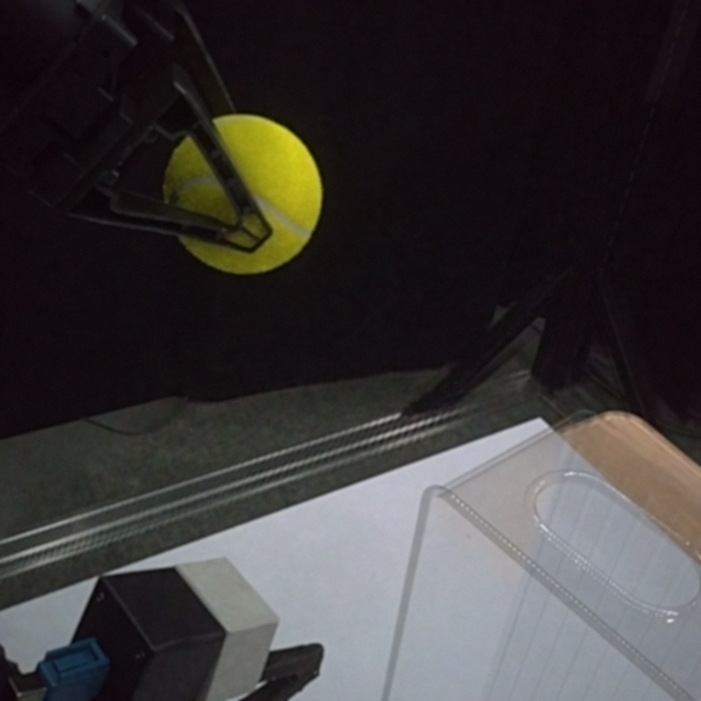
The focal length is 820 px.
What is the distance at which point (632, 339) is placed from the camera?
1886mm

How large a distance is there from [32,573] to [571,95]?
1410 mm

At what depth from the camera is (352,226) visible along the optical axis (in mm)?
1546

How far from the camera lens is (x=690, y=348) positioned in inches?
68.28

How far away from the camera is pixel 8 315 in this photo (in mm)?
1411

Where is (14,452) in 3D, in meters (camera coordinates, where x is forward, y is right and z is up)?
(1.527, -0.629, -0.191)

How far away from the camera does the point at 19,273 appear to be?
1367 millimetres

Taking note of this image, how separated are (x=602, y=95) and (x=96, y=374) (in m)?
1.186

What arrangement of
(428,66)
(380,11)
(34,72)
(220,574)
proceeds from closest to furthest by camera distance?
(220,574)
(34,72)
(380,11)
(428,66)

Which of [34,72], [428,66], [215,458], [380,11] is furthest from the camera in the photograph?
[215,458]

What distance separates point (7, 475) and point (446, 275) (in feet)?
3.064

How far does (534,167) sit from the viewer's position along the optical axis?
1.866 meters

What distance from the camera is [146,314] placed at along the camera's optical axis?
154.3cm

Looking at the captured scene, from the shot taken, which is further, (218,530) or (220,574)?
(218,530)

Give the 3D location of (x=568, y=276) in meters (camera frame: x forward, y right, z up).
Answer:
(1.598, 0.427, 0.144)

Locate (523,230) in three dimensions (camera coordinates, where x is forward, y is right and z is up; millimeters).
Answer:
(1958, 415, 288)

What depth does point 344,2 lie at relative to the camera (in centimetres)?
129.1

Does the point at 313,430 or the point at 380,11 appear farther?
the point at 313,430

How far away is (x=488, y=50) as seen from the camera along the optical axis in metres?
1.430

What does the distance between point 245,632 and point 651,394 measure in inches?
70.22

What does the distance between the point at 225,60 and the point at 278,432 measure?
0.720 metres

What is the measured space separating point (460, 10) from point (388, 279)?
0.529 meters

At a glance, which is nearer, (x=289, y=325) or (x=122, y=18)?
(x=122, y=18)
